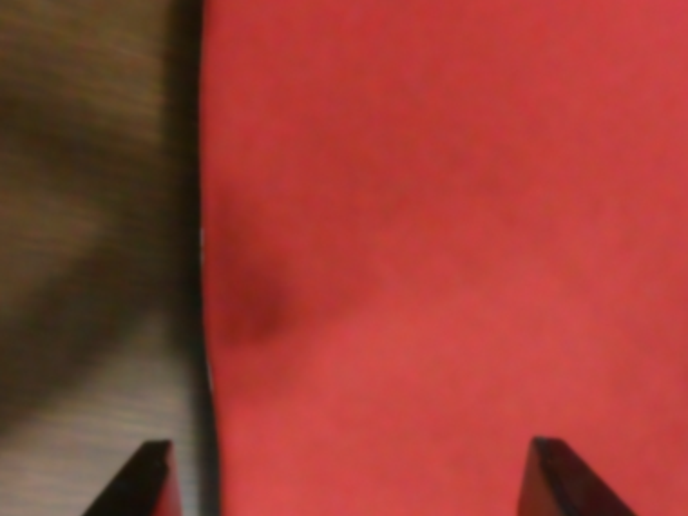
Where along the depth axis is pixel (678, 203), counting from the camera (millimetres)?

163

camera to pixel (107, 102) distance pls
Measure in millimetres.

142

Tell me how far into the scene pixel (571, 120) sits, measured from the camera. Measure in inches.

6.0

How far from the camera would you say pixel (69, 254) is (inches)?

5.5

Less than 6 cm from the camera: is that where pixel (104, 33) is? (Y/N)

N

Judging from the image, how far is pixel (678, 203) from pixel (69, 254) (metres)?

0.104

